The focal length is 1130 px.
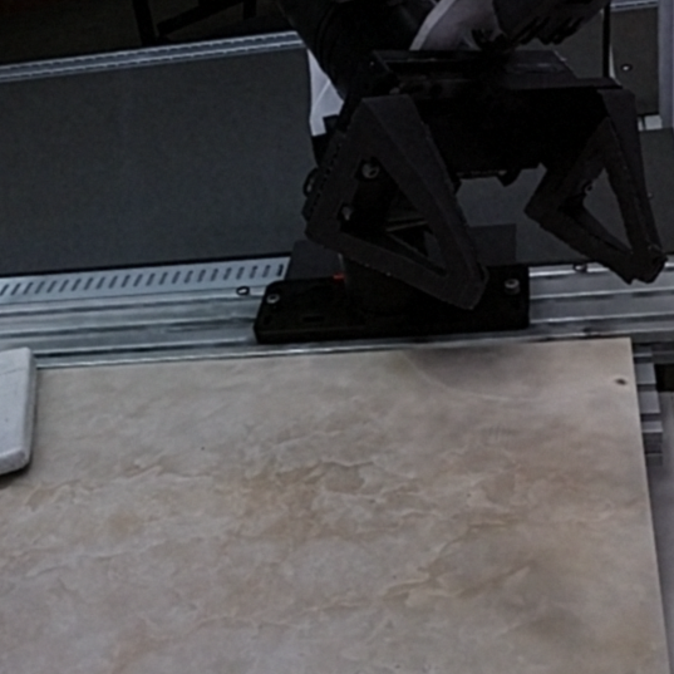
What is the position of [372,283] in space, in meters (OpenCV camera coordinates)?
(0.024, -0.038, 0.787)

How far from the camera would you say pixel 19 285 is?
0.97 meters

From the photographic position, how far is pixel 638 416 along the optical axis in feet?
2.29

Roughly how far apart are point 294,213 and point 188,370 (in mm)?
214

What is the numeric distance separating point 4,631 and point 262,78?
75.2cm

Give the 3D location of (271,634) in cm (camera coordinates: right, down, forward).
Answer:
(-3.5, 16.0, 60.8)

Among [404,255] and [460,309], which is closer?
[404,255]

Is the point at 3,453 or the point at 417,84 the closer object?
the point at 417,84

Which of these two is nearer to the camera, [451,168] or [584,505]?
[451,168]

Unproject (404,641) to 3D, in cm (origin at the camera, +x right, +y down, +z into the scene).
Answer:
(3.5, 15.9, 58.9)

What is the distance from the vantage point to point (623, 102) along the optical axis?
467 mm

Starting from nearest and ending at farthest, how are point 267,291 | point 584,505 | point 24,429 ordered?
1. point 584,505
2. point 24,429
3. point 267,291

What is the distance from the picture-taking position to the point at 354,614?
24.00 inches

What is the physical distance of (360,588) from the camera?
624 millimetres

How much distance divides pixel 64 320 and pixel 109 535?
263 millimetres

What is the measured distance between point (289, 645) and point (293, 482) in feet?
0.42

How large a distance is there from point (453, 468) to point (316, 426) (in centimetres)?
10.3

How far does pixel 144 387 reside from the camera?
81.4 centimetres

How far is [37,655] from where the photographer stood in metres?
0.62

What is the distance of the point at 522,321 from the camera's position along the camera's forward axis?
786 mm

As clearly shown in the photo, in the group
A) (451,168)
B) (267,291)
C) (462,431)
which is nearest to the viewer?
(451,168)

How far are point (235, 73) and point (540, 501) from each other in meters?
0.76

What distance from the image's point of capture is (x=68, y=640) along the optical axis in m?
0.63
